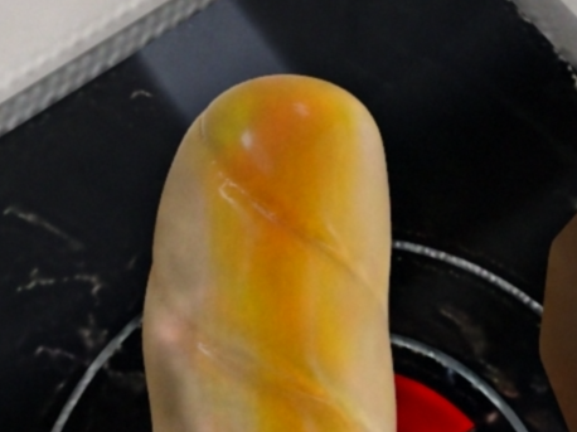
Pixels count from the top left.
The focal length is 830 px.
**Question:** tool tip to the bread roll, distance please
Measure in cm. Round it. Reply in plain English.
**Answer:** The gap is 2 centimeters.

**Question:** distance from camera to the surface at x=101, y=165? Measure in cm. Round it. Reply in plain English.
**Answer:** About 14 centimeters.

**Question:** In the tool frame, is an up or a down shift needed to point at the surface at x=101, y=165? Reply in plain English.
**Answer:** Move down.

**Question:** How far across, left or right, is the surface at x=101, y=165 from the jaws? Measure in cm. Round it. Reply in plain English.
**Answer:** Maybe 3 centimeters to the left.

